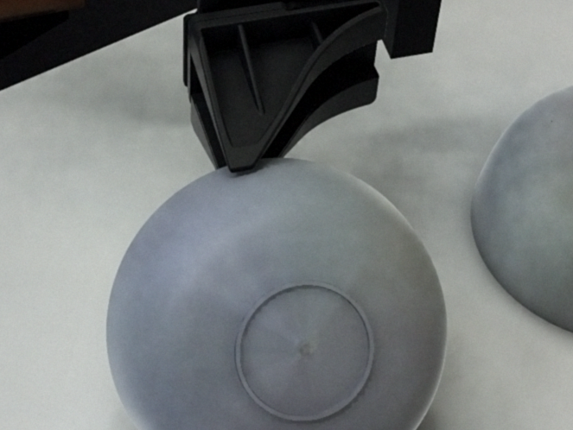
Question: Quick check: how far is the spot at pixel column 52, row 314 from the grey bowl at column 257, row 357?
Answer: About 18.3 centimetres

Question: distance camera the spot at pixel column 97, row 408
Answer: About 82.6 centimetres

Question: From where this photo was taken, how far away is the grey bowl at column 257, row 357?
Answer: About 72.2 centimetres

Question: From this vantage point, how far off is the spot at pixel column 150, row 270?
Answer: About 73.4 centimetres

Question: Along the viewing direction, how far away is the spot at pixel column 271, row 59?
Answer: About 79.2 centimetres

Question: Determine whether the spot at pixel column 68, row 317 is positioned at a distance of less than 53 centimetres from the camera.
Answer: No

